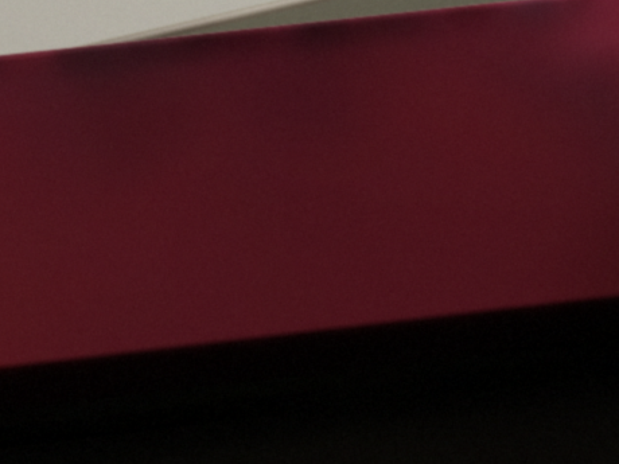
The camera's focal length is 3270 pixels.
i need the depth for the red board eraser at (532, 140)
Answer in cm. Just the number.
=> 41.7
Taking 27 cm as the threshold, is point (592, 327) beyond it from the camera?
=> Yes.
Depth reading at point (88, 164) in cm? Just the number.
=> 41.2
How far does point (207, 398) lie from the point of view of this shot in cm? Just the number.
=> 42.0
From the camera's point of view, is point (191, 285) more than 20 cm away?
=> Yes.
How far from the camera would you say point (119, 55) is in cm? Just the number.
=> 41.8
